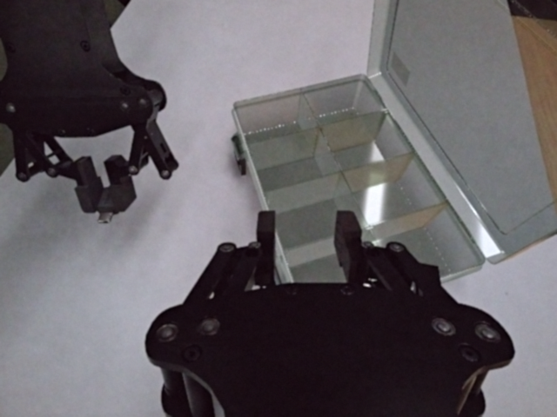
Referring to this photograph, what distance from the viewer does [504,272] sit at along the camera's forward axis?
0.247 metres

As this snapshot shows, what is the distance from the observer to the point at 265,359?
71mm

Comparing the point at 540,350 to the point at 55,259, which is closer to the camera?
the point at 540,350

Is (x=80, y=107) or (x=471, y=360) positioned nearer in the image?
(x=471, y=360)

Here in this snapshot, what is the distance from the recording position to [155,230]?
263mm

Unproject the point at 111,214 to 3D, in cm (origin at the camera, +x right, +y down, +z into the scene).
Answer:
(-10.7, 0.4, 20.1)

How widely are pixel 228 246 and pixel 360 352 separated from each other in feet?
0.199

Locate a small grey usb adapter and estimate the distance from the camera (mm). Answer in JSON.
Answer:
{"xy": [109, 210], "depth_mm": 200}

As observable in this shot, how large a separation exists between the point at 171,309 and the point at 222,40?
380 mm

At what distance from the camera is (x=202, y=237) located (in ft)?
0.854

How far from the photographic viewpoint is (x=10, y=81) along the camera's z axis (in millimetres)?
159

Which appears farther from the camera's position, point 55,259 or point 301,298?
point 55,259

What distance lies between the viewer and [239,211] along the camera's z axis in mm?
272

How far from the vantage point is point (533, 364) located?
8.53 inches

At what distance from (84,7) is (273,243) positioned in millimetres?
143

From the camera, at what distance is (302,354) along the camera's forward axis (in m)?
0.072

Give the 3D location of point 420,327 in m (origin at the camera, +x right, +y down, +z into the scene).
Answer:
(0.036, 0.030, 0.079)
